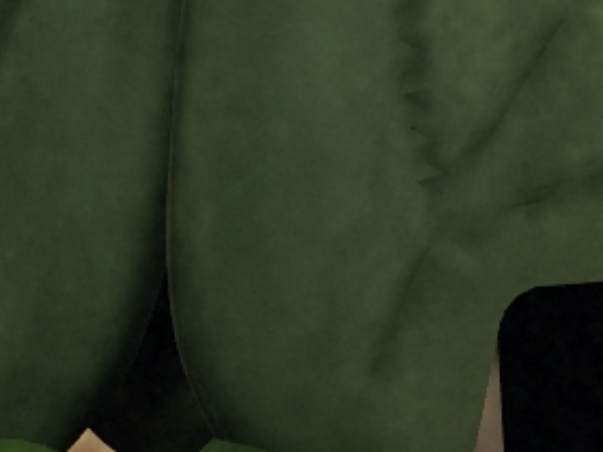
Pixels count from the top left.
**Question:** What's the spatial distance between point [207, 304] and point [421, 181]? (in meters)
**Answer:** Around 0.014 m

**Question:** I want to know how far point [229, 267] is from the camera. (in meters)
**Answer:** Around 0.087 m

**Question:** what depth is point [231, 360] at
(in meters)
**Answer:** Around 0.088 m

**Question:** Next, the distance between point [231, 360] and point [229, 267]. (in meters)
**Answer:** Around 0.005 m

